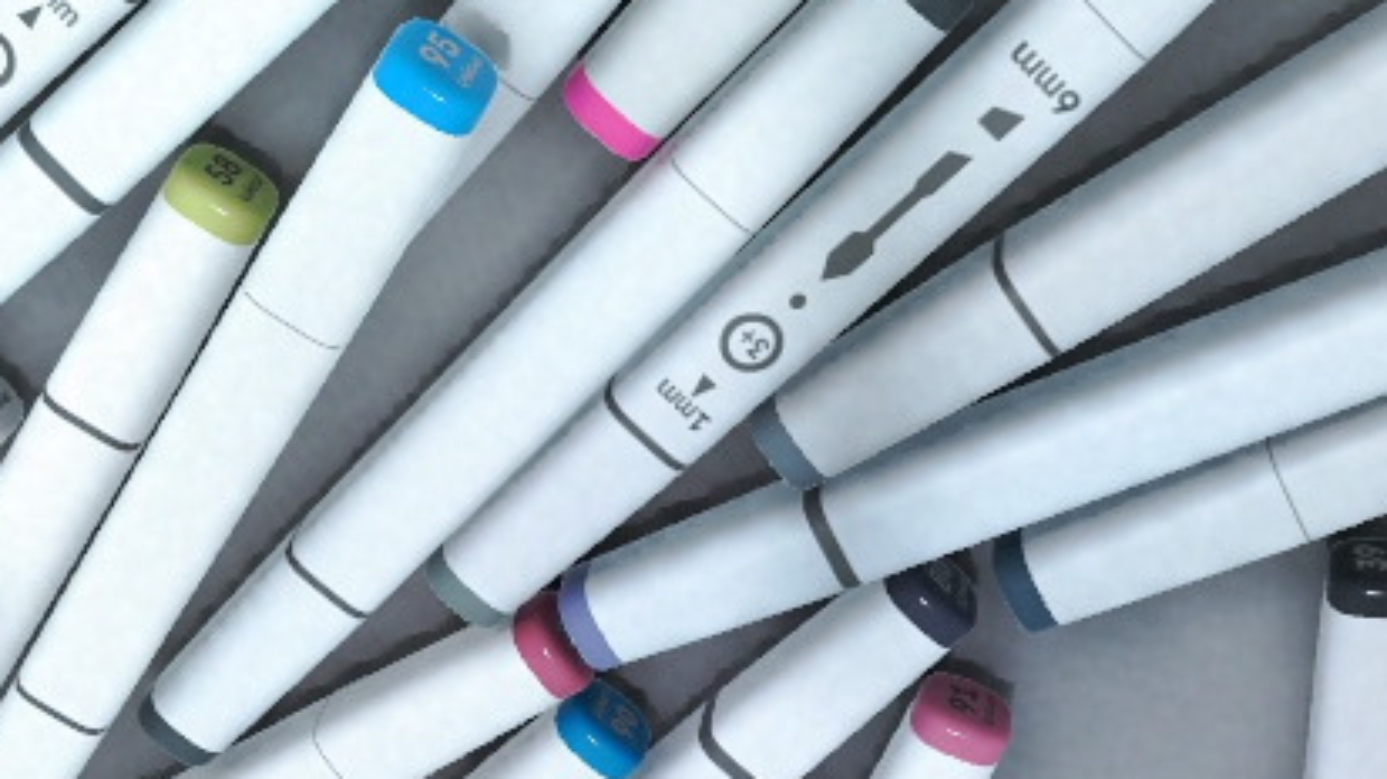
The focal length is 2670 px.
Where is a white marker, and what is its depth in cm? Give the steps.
Pixel: (337, 209)
Edges: (161, 421), (261, 481)
Size in the image = √((261 − 161)² + (481 − 421)²) = 117 px
True size ≈ 1.4 cm
Distance from the camera = focal length × true size ÷ size in the image = 2670 × 1.4 ÷ 117 = 31.9 cm
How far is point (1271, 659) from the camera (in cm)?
35.3
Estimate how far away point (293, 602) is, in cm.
35.1
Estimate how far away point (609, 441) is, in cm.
33.3
